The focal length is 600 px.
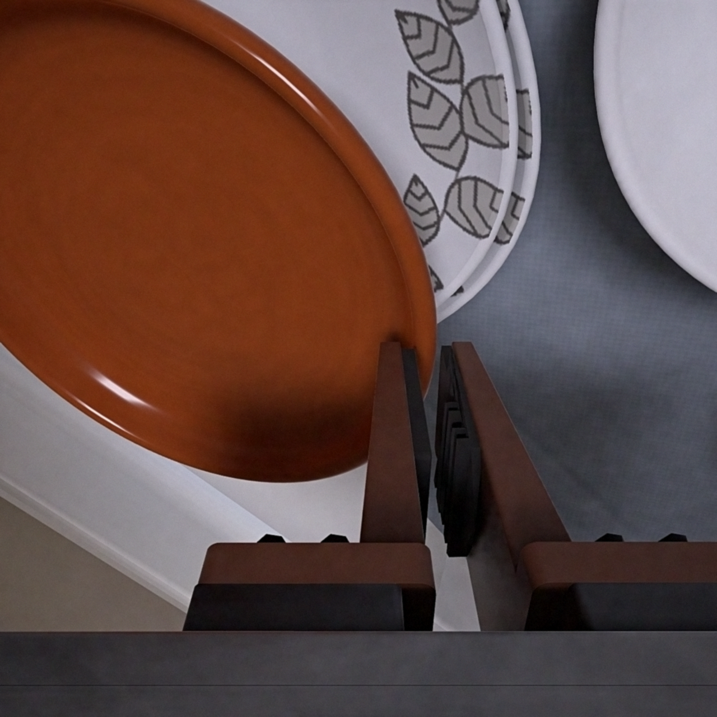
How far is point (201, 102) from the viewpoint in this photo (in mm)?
124

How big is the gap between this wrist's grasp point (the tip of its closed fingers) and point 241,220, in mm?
58

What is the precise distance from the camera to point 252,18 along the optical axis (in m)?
0.16

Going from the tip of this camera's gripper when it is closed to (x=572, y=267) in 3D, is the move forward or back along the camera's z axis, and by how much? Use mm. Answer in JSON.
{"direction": "forward", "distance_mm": 58}

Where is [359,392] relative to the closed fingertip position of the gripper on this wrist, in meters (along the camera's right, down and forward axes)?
(-0.014, 0.001, 0.030)

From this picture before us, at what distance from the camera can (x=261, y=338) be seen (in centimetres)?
16.4

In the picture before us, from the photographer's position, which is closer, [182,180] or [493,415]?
[493,415]

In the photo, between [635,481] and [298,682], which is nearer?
[298,682]

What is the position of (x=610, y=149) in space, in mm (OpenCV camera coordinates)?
(46, -38, 110)

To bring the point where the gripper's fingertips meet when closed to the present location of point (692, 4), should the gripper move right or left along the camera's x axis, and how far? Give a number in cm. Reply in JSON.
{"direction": "right", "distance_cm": 5.2}

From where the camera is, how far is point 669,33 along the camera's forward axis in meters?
0.12

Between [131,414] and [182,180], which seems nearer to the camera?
[182,180]

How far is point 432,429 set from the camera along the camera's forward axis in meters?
0.27

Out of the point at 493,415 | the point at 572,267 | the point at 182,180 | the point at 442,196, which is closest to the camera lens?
the point at 493,415

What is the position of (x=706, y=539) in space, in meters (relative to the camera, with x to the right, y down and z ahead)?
(0.147, 0.076, 0.255)

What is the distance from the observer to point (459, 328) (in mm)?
223

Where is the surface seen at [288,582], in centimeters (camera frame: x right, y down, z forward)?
(-0.8, 2.5, 6.8)

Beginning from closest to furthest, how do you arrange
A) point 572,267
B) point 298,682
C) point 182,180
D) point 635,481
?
point 298,682
point 182,180
point 572,267
point 635,481

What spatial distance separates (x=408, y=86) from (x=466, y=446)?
3.74 inches

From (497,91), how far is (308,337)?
2.87 inches

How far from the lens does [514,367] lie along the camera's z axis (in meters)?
0.23

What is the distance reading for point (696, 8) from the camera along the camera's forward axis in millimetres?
120

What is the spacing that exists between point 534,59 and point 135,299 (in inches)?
4.91

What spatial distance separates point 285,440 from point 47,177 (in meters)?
0.10

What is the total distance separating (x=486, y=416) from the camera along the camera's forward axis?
0.10 m

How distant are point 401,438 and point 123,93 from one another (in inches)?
3.72
